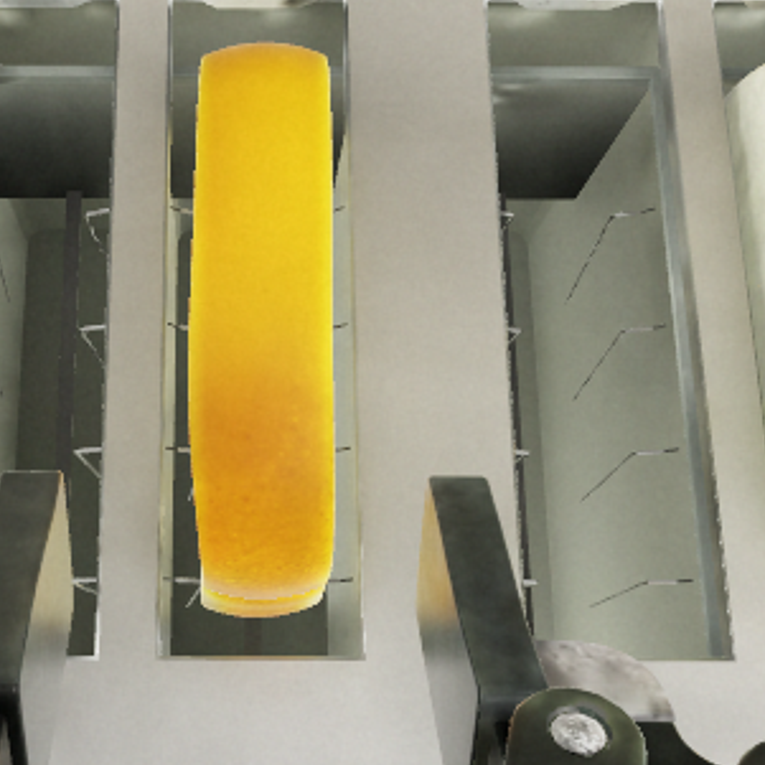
Q: Looking at the picture, what's the actual width of the bread slice at (257, 202)? Use mm.
A: 21
Q: The bread slice at (257, 202): how long? Use mm.
A: 95
